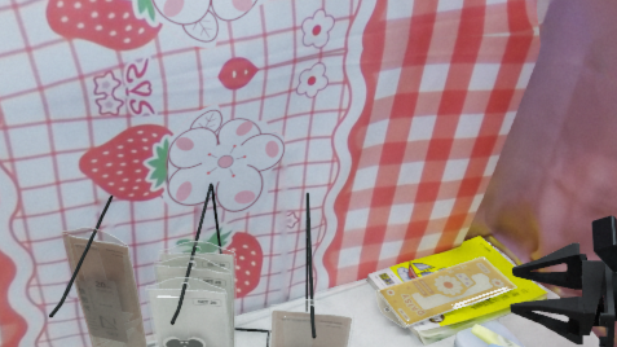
Prompt: Is the orange ruler set packet located at x=406, y=307 at less than 50 cm from the camera?
(A) Yes (B) No
Response: B

Prompt: How far is it from the orange ruler set packet located at x=406, y=307 over to pixel x=595, y=272?
(A) 19.0 cm (B) 54.1 cm (C) 32.1 cm
Response: C

Prompt: Out of pixel x=615, y=255 and pixel x=578, y=288, which is closer in?
(A) pixel x=615, y=255 (B) pixel x=578, y=288
Response: A

Prompt: Depth to pixel x=595, y=272, please.
(A) 61.4 cm (B) 30.6 cm
Response: A

Prompt: Estimate how far from the lens pixel x=613, y=297 is.
(A) 59.8 cm (B) 39.7 cm (C) 26.4 cm (D) 17.5 cm
Response: A

